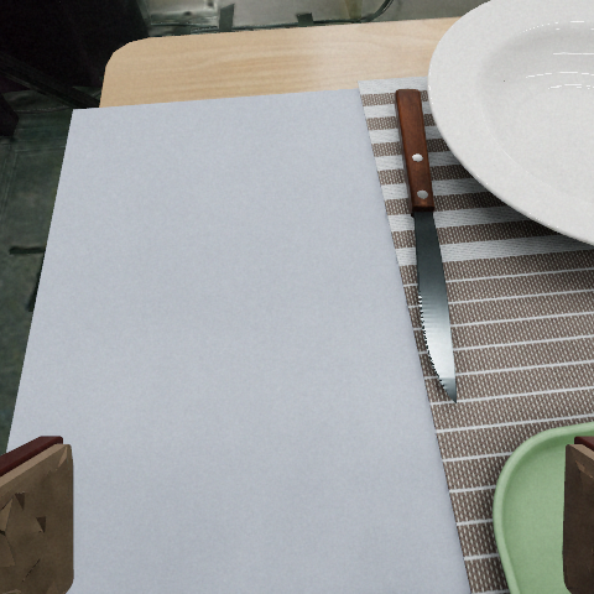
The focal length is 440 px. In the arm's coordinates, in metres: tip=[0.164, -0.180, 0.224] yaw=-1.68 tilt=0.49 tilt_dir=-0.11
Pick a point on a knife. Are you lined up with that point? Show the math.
Knife: pixel (432, 281)
Going straight down, the gripper lands at: (319, 514)
Gap right in the picture ≈ 0.059 m
Gap up in the picture ≈ 0.109 m
Picture right, in the arm's axes = (cos(yaw), sin(yaw)) = (cos(-1.68), sin(-1.68)) = (-0.109, -0.994)
Picture up, in the arm's axes = (-sin(yaw), cos(yaw)) = (0.994, -0.109)
Move = gap right × picture right + gap up × picture up = 0.059 × (-0.109, -0.994) + 0.109 × (0.994, -0.109) = (0.102, -0.071) m
Goal = tip + move = (0.164, -0.180) + (0.102, -0.071) = (0.266, -0.251) m
Length of the move = √(0.102² + (-0.071)²) = 0.124 m
Lined up (within 0.02 m)? 0.124 ≥ 0.02, so no
